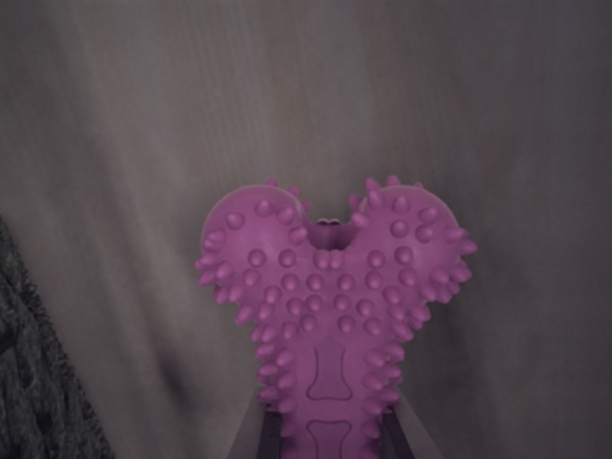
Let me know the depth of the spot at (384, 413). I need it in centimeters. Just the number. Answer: 14.3
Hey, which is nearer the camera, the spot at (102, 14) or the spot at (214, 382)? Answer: spot at (102, 14)
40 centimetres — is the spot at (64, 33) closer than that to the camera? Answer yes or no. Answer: Yes.
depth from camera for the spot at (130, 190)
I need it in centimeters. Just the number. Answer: 20.0
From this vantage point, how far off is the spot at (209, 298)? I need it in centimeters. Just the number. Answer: 21.1
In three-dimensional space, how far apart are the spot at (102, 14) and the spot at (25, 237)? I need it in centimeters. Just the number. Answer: 7.7
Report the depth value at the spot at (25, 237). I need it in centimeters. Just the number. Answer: 20.7
